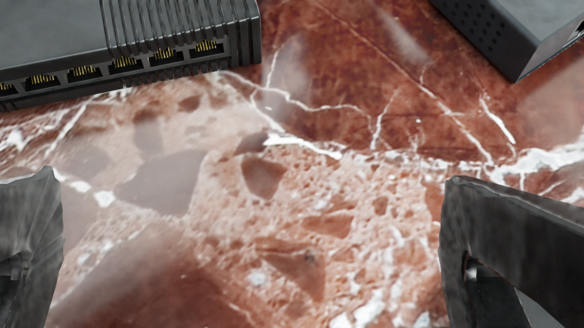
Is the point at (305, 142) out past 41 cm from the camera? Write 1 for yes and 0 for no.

0

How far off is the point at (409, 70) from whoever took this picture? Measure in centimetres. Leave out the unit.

24.0

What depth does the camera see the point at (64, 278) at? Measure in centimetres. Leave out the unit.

20.3

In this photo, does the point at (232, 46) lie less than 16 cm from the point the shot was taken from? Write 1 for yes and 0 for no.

0

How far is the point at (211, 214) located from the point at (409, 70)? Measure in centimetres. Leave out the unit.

9.2

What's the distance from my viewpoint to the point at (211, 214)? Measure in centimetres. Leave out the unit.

21.3

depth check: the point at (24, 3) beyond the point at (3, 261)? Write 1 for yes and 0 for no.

1

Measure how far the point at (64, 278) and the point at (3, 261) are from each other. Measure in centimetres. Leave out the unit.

11.7

